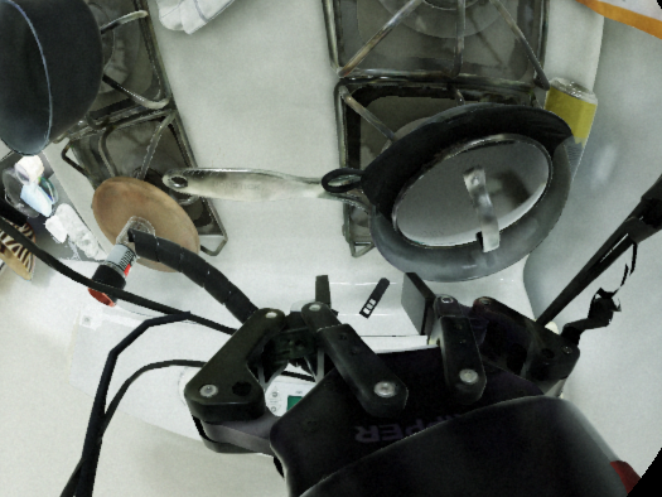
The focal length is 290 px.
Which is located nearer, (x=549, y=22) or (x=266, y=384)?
(x=266, y=384)

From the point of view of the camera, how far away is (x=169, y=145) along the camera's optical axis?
31.2 cm

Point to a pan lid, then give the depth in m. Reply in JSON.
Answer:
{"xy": [444, 186], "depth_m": 0.207}

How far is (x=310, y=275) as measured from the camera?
0.43 m

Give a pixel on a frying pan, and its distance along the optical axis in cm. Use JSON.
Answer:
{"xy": [542, 222], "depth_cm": 25.3}

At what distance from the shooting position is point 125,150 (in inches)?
12.40

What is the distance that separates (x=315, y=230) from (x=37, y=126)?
38.5cm

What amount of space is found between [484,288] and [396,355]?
0.38 metres

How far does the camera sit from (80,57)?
0.432 feet

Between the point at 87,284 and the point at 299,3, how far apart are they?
0.830 feet

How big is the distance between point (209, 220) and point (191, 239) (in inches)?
2.74

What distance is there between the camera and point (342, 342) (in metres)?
0.09

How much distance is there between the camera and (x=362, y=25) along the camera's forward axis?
0.21m

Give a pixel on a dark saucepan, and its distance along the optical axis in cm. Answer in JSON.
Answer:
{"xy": [58, 40], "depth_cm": 10.2}

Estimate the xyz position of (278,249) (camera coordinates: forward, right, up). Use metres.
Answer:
(0.411, -0.077, -0.001)

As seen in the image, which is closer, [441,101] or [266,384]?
[266,384]

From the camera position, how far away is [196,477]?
1.273 feet

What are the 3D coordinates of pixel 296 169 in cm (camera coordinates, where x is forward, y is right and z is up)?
(31.0, -3.8, 8.8)

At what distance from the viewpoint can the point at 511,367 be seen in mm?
101

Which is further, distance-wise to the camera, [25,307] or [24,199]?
[25,307]
